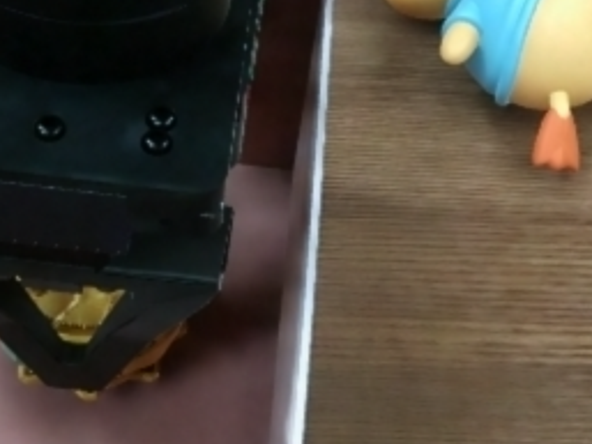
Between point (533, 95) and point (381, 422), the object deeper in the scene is point (533, 95).
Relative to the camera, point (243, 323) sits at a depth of 14.5 inches.
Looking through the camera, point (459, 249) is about 15.6 inches away.
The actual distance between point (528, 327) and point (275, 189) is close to 3.4 inches.
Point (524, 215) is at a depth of 16.0 inches.
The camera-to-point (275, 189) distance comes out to 15.7 inches.
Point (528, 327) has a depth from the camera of 14.9 inches.
